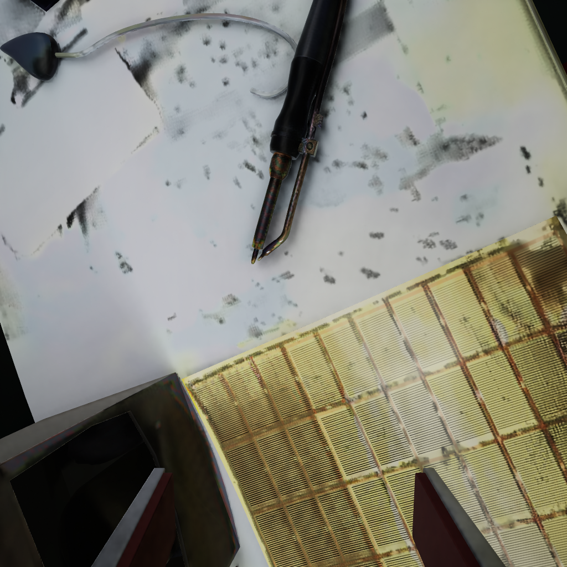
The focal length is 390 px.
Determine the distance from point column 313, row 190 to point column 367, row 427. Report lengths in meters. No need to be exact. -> approx. 0.15 meters
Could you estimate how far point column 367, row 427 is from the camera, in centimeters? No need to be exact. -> approx. 25 centimeters
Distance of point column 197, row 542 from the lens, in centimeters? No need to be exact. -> approx. 24 centimeters
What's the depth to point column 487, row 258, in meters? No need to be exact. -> approx. 0.22 meters
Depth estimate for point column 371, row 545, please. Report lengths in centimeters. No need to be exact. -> approx. 25 centimeters
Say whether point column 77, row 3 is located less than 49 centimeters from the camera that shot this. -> yes
